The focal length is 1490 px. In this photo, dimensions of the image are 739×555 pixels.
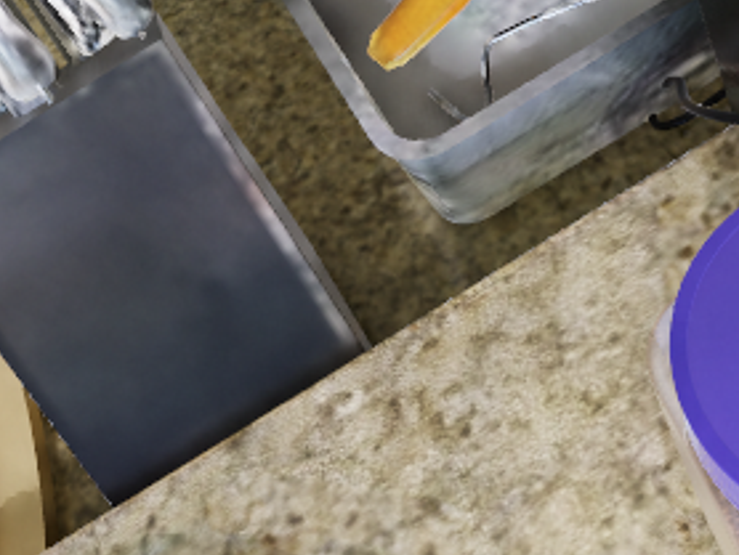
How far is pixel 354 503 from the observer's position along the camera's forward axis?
2.048 feet

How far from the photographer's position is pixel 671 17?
0.74 metres

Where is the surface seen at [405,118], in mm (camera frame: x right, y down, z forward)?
(21, -92, 859)

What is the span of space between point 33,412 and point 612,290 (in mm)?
358

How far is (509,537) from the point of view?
1.952 feet

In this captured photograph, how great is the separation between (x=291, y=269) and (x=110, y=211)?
8.6 cm

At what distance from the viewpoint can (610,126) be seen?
0.80 meters

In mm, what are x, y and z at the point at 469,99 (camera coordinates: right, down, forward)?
(57, -102, 850)

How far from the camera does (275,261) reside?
68.4 cm

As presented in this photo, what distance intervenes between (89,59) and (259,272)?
0.14 meters

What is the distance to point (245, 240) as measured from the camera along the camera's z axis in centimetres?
67.9

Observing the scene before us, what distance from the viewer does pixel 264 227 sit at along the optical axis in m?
0.68

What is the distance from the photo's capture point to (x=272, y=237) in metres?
0.68

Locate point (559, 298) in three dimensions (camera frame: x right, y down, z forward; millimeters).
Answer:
(81, 9, 639)

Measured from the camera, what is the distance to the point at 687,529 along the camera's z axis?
0.57m
